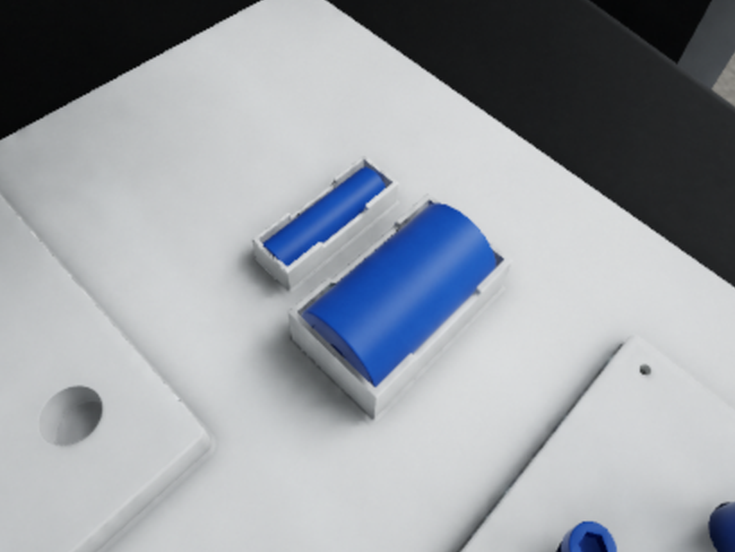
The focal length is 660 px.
The span of the thick blue cylinder at (x=389, y=298) along its longest direction is 2.3 in.
Looking through the camera, the thin blue rod is about 9.1 in away.
The distance from the camera to the thick blue cylinder at (x=389, y=298) comes out to 7.7 in.
